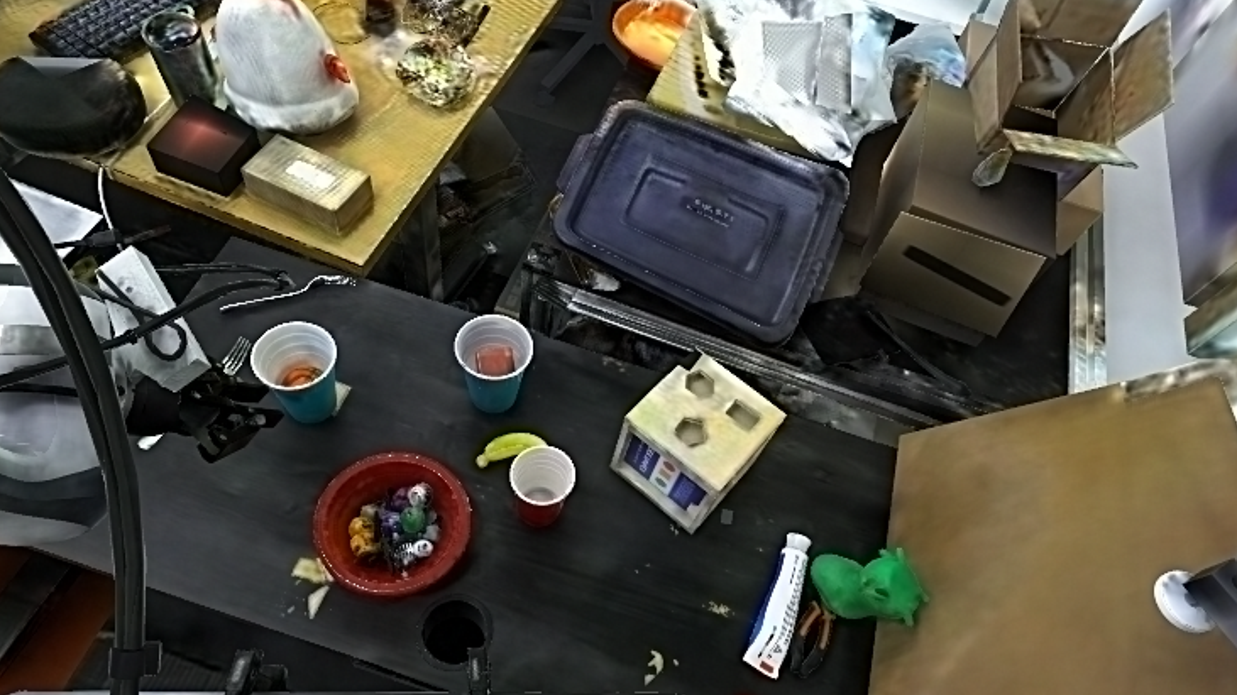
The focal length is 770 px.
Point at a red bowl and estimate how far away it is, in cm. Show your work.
Location: (373, 477)
Edges: (313, 525), (471, 525)
Size in the image = 471 - 313 = 158 px
Actual size ≈ 17.9 cm
Depth = focal length · actual size / size in the image = 770 · 17.9 / 158 = 87.2 cm
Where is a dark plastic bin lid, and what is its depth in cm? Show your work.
Location: (740, 246)
Edges: (573, 146), (828, 273)
Size in the image = √((828 - 573)² + (273 - 146)²) = 285 px
Actual size ≈ 39.6 cm
Depth = focal length · actual size / size in the image = 770 · 39.6 / 285 = 107.0 cm
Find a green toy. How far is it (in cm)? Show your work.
Location: (840, 582)
Edges: (819, 594), (918, 585)
Size in the image = √((918 - 819)² + (594 - 585)²) = 99 px
Actual size ≈ 11.3 cm
Depth = focal length · actual size / size in the image = 770 · 11.3 / 99 = 87.9 cm
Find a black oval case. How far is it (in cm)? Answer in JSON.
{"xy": [76, 109], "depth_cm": 110.5}
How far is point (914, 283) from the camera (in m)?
1.03
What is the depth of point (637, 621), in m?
0.92
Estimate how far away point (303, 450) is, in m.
0.98
